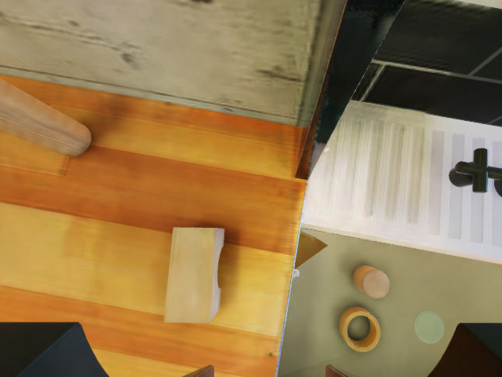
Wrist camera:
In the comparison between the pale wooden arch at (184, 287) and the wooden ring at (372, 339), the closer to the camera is the pale wooden arch.
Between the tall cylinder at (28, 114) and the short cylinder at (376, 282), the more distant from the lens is the short cylinder.
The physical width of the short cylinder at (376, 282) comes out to three centimetres.
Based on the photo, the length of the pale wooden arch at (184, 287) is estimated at six centimetres.
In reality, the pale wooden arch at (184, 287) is three centimetres wide.
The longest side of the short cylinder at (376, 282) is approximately four centimetres.
